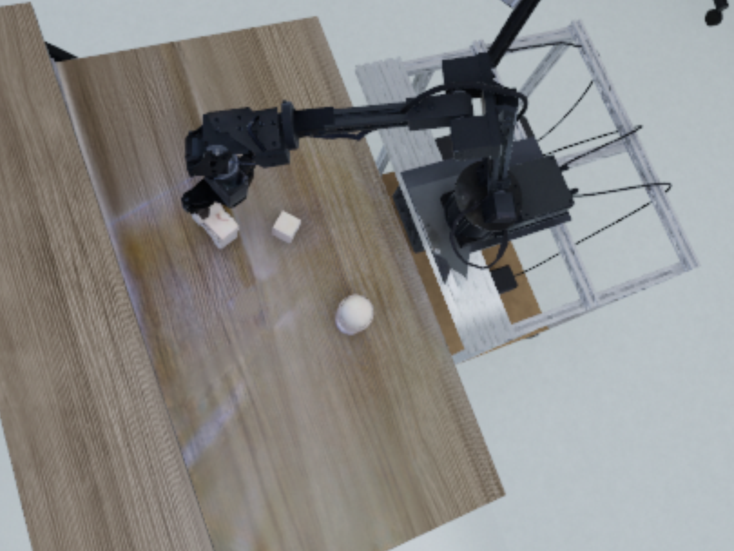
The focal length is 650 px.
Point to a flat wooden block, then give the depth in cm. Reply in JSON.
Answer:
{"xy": [222, 231], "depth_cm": 88.0}

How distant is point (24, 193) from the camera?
2.539 feet

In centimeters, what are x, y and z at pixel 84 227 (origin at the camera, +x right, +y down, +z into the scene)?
(-32.7, -5.6, 77.6)

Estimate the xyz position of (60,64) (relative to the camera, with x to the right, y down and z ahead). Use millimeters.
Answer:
(-444, -307, 964)

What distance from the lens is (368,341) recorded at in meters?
0.94

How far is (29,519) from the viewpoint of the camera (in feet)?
2.26

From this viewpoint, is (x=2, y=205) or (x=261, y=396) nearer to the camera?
(x=2, y=205)

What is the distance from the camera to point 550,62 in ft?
4.18

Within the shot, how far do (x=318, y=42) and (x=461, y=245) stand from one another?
0.41m

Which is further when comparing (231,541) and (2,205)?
(231,541)

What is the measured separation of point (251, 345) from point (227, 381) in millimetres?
57

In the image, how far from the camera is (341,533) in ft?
2.85

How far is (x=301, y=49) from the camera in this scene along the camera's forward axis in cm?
104.5

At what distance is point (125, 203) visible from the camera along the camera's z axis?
3.046ft

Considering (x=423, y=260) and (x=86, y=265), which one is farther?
(x=423, y=260)

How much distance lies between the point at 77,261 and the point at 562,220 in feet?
2.34

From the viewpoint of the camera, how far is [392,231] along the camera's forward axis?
0.99 meters

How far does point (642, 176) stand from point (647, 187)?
0.071 feet
